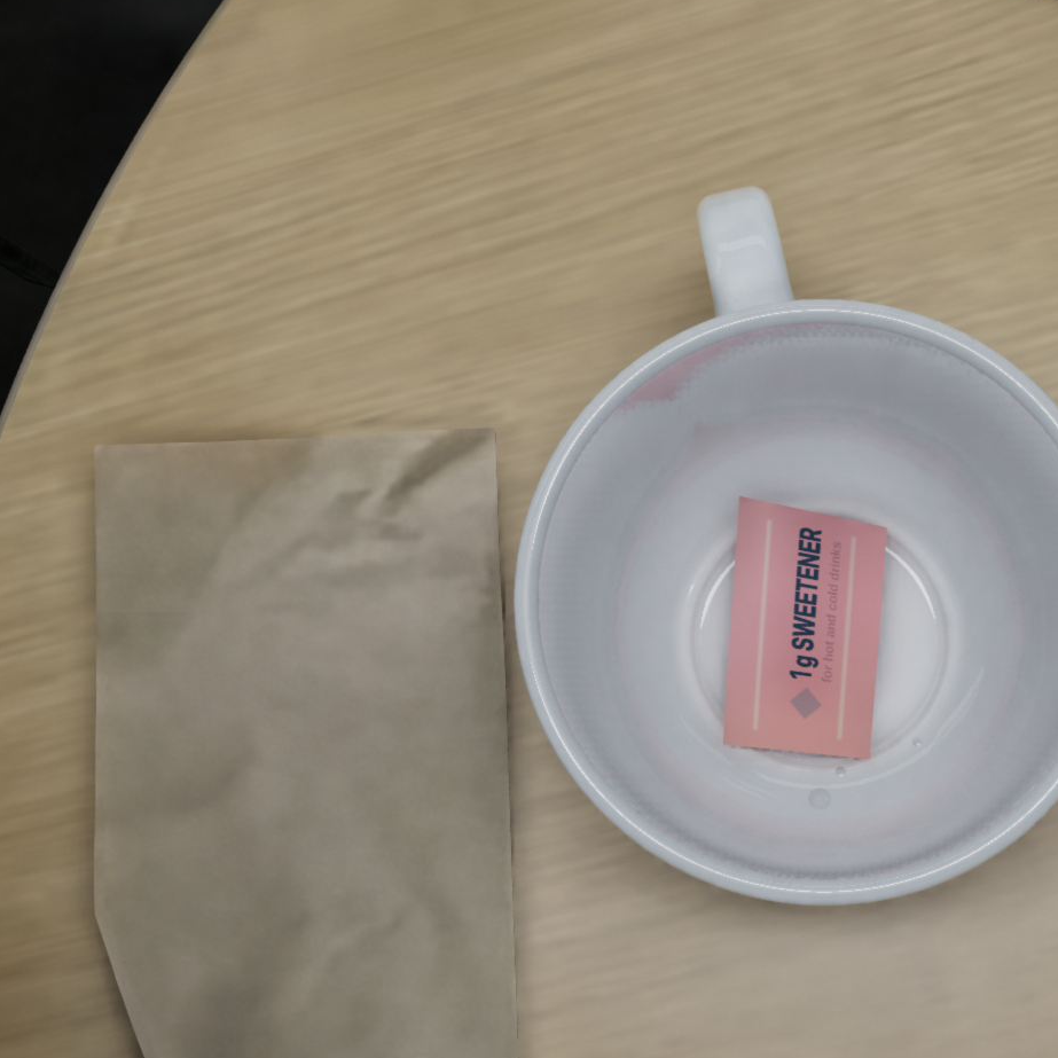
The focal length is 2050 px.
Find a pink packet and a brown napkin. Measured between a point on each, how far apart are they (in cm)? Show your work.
Pink packet: at (822, 558), depth ≈ 47.5 cm
Brown napkin: at (289, 864), depth ≈ 49.6 cm
Offset in the image plane ≈ 14.6 cm
Depth offset = 49.6 − 47.5 = 2.1 cm
Total distance = √(offset in the image plane² + depth offset²) = √(14.6² + 2.1²) = 14.8 cm
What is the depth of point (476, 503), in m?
0.504
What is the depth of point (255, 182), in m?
0.529
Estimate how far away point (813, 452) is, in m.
0.477
